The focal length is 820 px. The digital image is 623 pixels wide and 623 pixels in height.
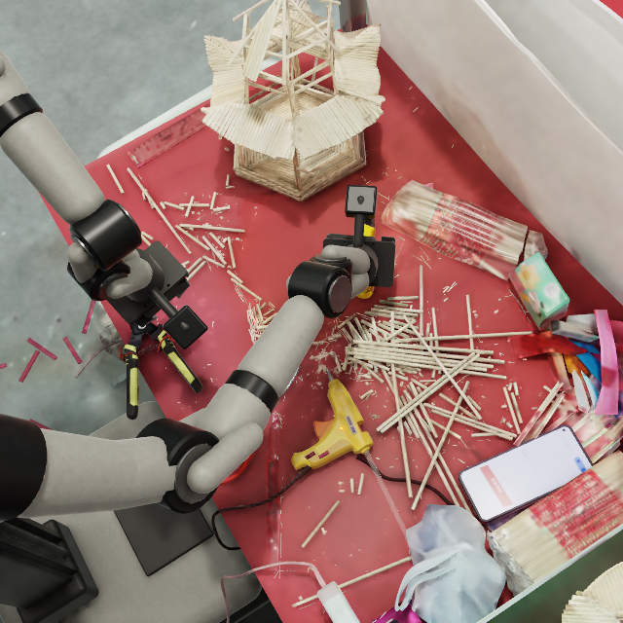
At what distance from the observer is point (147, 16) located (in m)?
2.475

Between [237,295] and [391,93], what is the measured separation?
445mm

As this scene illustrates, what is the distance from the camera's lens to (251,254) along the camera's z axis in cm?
128.5

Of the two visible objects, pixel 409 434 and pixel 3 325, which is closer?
pixel 409 434

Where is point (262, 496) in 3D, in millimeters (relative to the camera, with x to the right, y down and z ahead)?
(-67, 254, 1126)

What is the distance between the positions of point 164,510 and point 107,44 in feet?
4.824

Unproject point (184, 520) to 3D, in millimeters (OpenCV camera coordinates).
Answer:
(-251, 412, 1624)

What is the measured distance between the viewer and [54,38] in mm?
2469

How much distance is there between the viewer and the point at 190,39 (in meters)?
2.423

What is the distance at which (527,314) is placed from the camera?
1205mm

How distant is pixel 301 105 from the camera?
1385mm

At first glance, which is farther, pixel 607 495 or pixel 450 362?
pixel 450 362

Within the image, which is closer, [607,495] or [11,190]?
[607,495]

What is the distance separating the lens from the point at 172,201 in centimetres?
133.9

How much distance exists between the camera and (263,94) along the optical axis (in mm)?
1413

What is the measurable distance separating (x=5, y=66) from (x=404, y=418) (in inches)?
26.57

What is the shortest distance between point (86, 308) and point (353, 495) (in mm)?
1179
